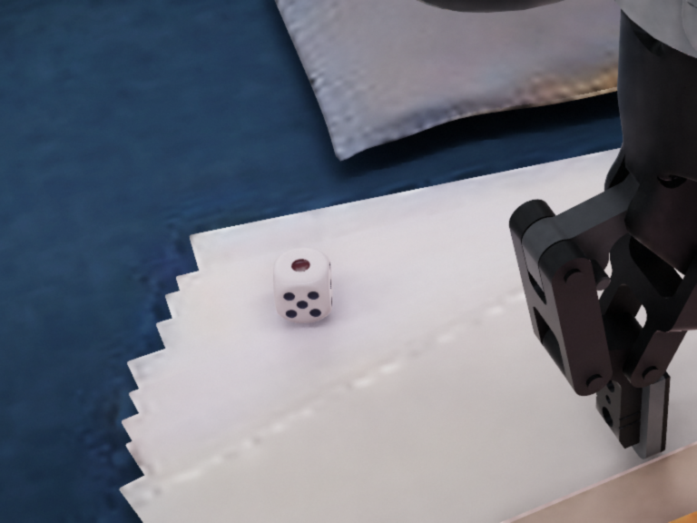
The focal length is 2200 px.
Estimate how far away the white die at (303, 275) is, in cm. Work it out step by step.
True size ~ 2.4 cm
Edges: (303, 248), (303, 323)
Size in the image = 323 - 248 = 75 px
Distance = focal length * true size / size in the image = 2200 * 2.4 / 75 = 70.4 cm
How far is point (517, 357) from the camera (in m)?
0.690
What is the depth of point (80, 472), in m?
0.675
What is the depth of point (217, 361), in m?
0.701
